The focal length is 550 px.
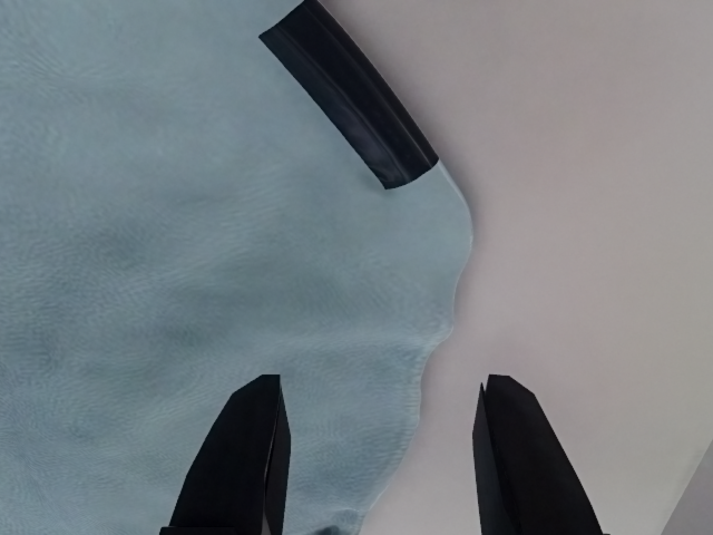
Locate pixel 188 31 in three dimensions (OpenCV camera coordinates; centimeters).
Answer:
(-3.6, -5.1, 12.0)

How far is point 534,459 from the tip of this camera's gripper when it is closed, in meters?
0.039

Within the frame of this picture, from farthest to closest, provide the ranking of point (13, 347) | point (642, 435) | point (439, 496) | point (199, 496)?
1. point (439, 496)
2. point (642, 435)
3. point (13, 347)
4. point (199, 496)

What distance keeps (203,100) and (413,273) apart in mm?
70

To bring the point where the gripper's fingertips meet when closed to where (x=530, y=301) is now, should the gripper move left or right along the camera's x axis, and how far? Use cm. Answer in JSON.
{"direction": "right", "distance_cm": 4.8}

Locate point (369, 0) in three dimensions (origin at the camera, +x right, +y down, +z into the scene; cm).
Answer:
(0.3, -5.7, 11.7)

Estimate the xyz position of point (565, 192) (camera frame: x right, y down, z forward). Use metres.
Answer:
(0.056, -0.020, 0.144)

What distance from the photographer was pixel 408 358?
0.174m

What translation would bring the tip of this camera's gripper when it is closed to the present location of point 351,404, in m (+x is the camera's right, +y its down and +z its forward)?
(-0.008, 0.016, 0.064)

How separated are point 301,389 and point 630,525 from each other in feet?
0.586

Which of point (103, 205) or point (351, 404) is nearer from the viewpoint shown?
point (103, 205)

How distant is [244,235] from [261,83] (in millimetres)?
44

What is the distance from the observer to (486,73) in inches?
4.93

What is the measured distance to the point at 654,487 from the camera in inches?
9.08

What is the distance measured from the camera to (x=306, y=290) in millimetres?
159

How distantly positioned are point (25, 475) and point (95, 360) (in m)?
0.081

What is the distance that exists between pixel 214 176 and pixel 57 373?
0.318 ft

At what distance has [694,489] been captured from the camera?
5.104 feet

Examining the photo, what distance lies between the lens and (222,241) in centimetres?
15.4

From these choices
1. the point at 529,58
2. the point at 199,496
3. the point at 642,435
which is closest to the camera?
the point at 199,496

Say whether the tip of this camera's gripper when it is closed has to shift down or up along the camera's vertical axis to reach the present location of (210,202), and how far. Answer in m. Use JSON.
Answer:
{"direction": "up", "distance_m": 0.050}

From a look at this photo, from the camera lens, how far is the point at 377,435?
0.668ft

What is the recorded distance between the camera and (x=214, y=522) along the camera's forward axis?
0.097 m

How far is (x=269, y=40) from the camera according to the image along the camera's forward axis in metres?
0.118

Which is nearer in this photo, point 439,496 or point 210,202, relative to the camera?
point 210,202

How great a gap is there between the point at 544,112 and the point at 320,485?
0.162 meters

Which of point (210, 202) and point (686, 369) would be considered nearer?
point (210, 202)
